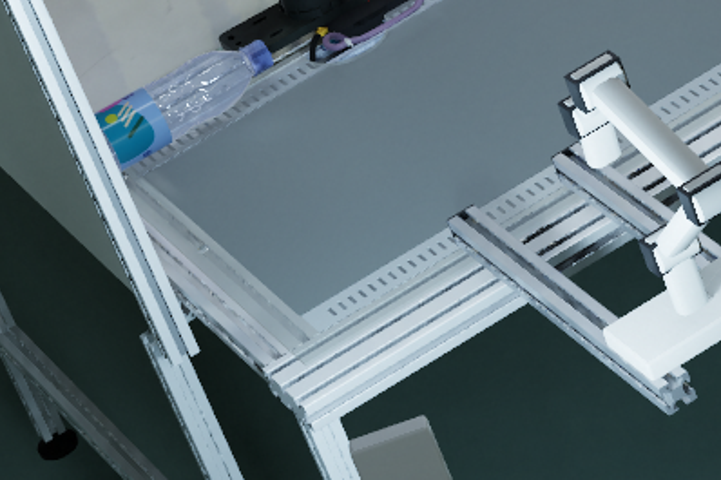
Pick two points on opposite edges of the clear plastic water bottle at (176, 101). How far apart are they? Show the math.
Real size ≈ 5.7 cm
Opposite edges: (162, 77), (191, 128)
Size in the image = √((191 - 162)² + (128 - 77)²) = 59 px
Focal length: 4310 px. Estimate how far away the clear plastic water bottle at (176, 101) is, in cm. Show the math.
Depth = focal length · real size / size in the image = 4310 · 5.7 / 59 = 416.4 cm
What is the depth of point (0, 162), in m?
4.517
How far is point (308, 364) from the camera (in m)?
3.895
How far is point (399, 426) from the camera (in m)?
3.280
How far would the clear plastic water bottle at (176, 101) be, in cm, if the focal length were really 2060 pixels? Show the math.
Depth = focal length · real size / size in the image = 2060 · 5.7 / 59 = 199.0 cm
